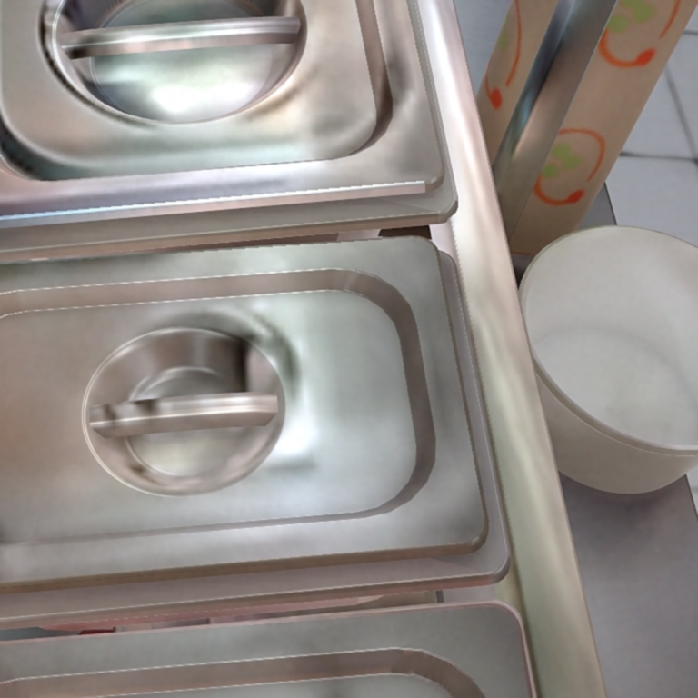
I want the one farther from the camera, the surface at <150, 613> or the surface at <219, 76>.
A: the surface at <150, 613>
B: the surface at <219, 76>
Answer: B
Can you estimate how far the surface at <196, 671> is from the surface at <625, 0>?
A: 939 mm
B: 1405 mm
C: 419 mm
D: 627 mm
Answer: C
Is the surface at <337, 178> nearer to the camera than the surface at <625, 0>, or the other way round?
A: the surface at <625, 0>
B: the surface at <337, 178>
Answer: B
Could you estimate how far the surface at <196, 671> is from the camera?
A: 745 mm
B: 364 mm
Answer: B
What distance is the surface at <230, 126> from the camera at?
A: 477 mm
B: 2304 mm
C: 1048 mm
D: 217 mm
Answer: A
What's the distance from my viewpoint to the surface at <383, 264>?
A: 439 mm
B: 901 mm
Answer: A
